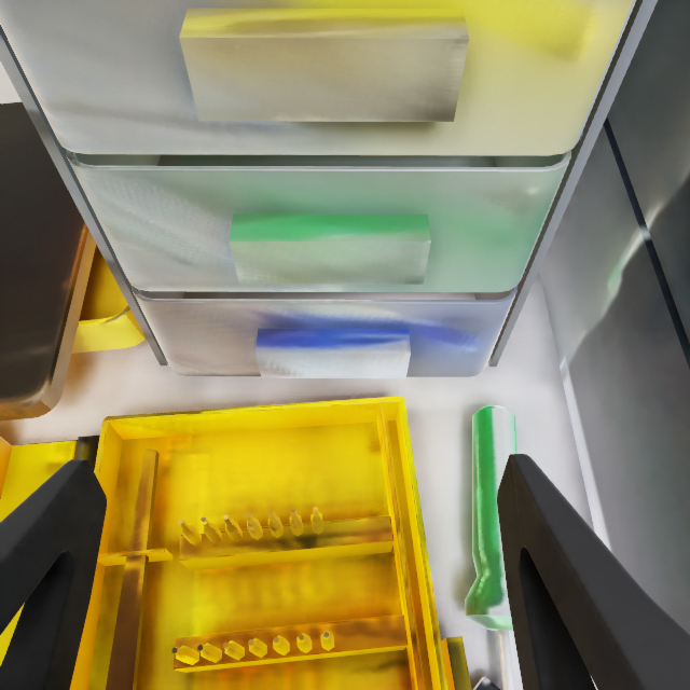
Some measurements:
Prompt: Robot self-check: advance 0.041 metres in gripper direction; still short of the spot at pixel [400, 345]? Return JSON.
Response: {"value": true}

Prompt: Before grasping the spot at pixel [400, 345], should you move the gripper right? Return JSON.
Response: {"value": true}

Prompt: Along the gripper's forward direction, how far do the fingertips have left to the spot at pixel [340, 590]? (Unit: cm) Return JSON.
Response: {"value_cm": 2.4}

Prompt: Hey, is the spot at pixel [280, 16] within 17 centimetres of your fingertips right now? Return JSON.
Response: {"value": true}

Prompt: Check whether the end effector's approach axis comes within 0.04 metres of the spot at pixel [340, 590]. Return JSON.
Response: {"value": false}

